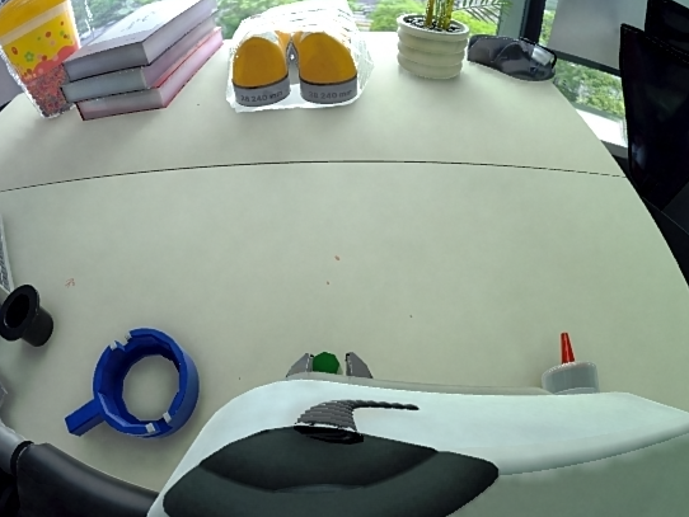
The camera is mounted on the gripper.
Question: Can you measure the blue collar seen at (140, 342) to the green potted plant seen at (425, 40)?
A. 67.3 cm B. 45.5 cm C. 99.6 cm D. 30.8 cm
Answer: B

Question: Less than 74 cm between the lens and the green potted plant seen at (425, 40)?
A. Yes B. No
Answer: A

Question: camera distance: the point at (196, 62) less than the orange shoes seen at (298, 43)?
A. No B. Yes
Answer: A

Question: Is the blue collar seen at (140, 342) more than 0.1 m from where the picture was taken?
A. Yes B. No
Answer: A

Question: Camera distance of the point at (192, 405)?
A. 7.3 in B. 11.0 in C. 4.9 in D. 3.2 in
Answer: A

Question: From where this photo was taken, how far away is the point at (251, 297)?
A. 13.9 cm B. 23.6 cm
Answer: B

